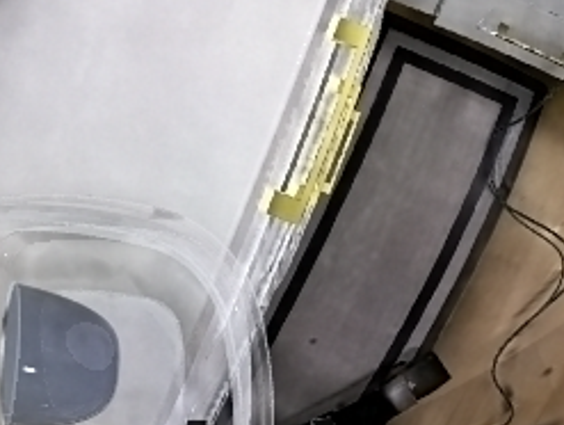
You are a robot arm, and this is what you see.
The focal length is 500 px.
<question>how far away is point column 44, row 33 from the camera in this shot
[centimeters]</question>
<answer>Roughly 21.8 centimeters.</answer>
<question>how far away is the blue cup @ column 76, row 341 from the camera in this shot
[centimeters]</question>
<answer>Roughly 18.0 centimeters.</answer>
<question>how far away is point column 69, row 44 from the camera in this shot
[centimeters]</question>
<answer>Roughly 21.6 centimeters.</answer>
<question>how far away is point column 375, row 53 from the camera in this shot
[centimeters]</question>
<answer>Roughly 107.7 centimeters.</answer>
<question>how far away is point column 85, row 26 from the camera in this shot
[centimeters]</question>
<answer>Roughly 21.5 centimeters.</answer>
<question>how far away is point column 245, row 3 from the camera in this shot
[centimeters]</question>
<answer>Roughly 20.4 centimeters.</answer>
